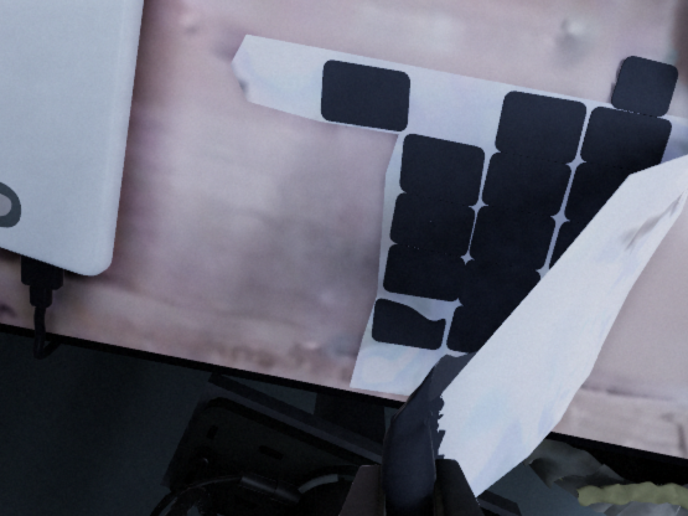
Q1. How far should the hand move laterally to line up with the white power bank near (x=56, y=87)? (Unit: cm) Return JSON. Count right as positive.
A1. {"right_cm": -15}

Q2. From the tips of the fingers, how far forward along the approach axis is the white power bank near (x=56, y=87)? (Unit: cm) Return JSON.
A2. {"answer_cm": 17}

